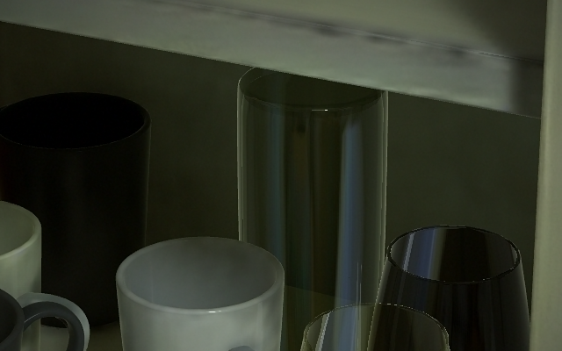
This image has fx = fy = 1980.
<question>nearer the camera? the surface at <537, 53> or the surface at <52, 321>
Format: JSON</question>
<answer>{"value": "surface at <537, 53>"}</answer>
<question>In this picture, how far from the camera is the surface at <11, 99>, in centimetres? Format: JSON</question>
<answer>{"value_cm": 120.4}</answer>
<question>how far between the surface at <176, 69> and the surface at <449, 182>
Answer in centimetres. Format: JSON</question>
<answer>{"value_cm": 17.6}</answer>
<question>how far is it the surface at <52, 321> to the surface at <11, 99>
Answer in centimetres. Format: JSON</question>
<answer>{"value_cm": 16.7}</answer>
<question>What distance separates the surface at <133, 122> from the camera, in centimetres? Format: JSON</question>
<answer>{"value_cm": 111.7}</answer>
